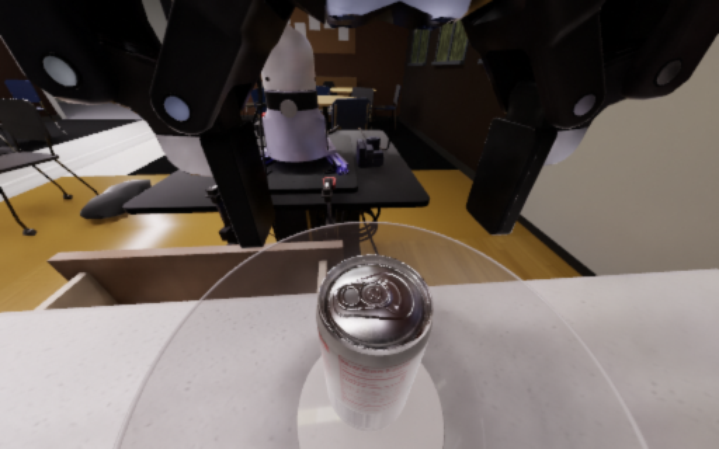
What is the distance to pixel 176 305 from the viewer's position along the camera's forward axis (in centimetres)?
22.1

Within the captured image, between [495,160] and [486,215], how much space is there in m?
0.020

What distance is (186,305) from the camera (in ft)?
0.725

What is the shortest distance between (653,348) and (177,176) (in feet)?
2.642

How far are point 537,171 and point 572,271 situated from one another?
6.411 feet

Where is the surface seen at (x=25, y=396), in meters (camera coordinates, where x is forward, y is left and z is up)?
(0.159, 0.236, -0.122)

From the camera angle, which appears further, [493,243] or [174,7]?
[493,243]

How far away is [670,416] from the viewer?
156 millimetres

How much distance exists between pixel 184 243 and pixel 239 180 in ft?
6.528

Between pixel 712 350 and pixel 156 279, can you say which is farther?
pixel 156 279

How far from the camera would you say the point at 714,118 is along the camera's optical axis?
91.3 cm

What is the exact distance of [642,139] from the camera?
1131 mm

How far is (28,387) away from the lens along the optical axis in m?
0.163

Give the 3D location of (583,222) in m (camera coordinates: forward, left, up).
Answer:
(1.419, -1.416, 0.013)

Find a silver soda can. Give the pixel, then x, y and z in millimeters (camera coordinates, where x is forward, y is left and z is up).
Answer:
(367, 378), at (94, -3, -64)

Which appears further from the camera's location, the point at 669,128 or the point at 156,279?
the point at 669,128

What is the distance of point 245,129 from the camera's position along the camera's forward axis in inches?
2.62

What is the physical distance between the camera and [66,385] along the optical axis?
16.4cm
